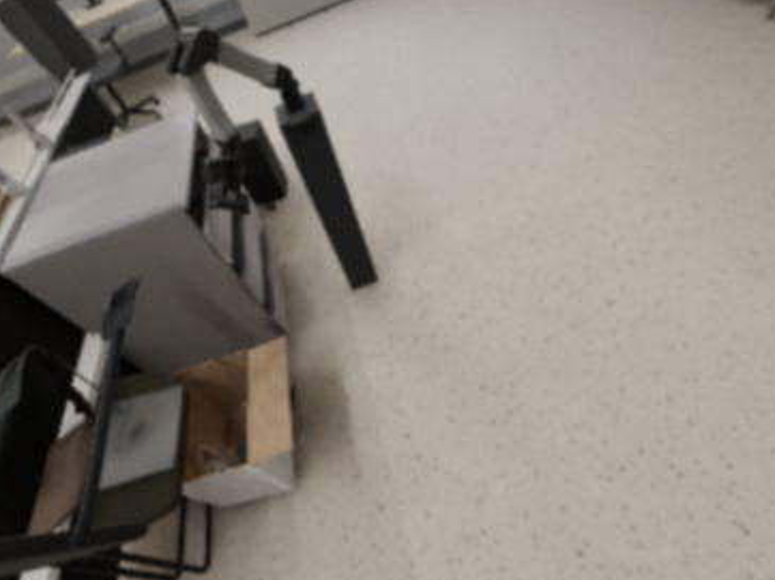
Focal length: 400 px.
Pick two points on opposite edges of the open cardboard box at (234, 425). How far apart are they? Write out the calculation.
Physical size ≈ 52.8 cm
Edge pixels: (230, 354), (240, 502)
Size in the image = √((240 − 230)² + (502 − 354)²) = 148 px
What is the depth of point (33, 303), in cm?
132.0
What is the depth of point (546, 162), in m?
2.082
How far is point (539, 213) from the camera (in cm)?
190.2
